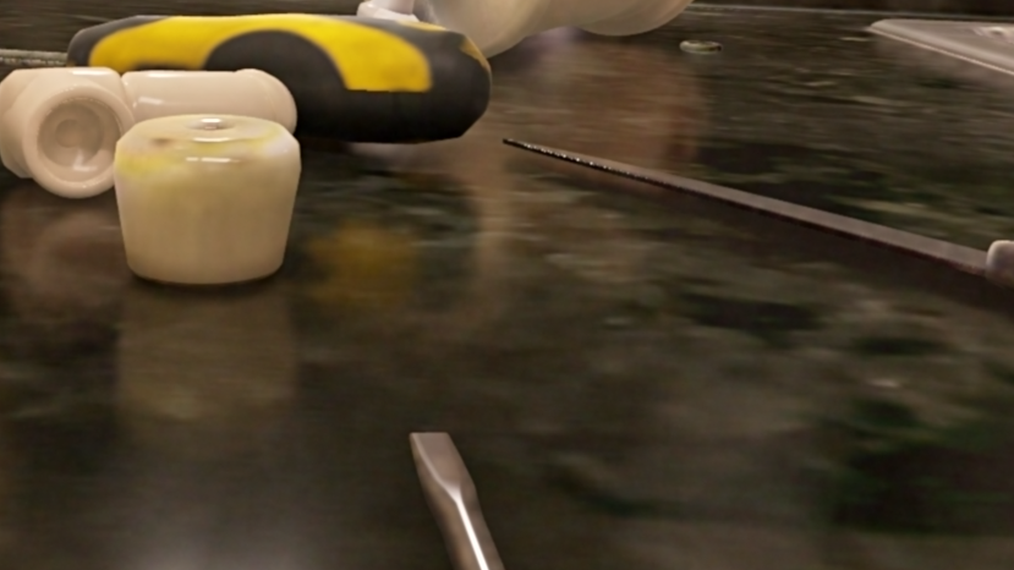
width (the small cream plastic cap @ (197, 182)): 20 mm.
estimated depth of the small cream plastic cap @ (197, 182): 141 mm.
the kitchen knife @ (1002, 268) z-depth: 149 mm.
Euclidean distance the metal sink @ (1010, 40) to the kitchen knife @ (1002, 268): 366 mm.
